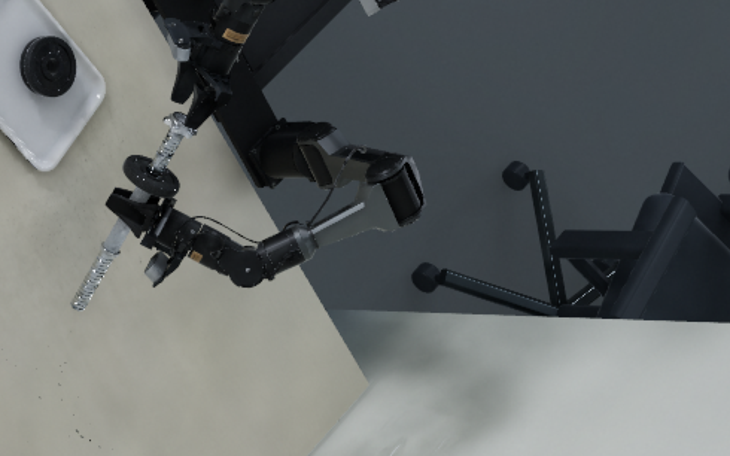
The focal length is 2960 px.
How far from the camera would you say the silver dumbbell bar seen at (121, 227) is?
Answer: Roughly 4.49 meters.
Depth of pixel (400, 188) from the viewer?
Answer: Roughly 4.49 meters.
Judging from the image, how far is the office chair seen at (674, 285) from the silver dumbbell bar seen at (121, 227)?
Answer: Roughly 1.97 meters.
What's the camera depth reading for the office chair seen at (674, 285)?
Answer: Roughly 6.17 meters.
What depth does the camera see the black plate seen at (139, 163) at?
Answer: Roughly 4.47 meters.
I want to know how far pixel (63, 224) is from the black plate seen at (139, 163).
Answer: Roughly 0.22 meters.
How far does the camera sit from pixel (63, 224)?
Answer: Roughly 4.62 meters.
